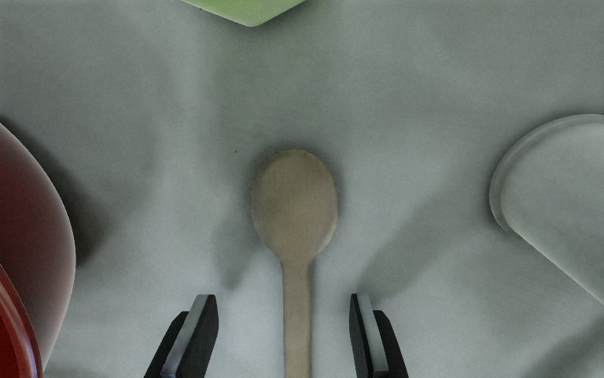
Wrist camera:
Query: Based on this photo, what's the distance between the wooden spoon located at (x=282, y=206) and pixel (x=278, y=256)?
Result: 2 cm
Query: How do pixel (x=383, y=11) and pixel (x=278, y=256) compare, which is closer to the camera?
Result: pixel (x=383, y=11)
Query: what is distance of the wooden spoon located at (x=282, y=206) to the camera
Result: 12 cm
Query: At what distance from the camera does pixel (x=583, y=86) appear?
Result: 9 cm
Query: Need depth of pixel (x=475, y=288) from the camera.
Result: 13 cm
